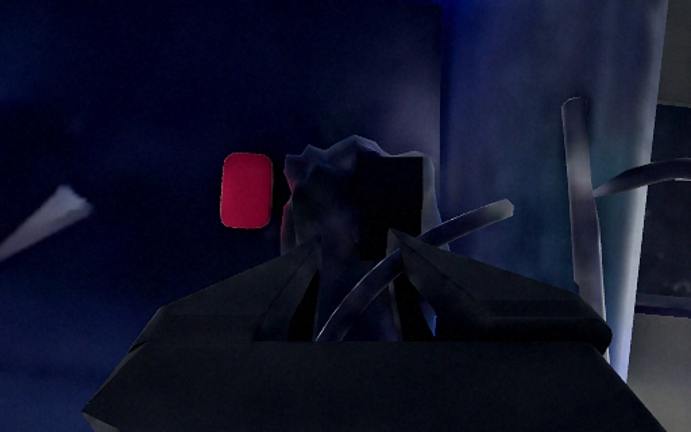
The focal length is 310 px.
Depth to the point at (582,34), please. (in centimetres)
approximately 10.2 cm
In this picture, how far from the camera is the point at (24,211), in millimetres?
approximately 212 mm
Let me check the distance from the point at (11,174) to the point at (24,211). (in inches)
approximately 1.4 in
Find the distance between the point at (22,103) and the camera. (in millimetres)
approximately 237 mm
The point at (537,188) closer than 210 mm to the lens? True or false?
true
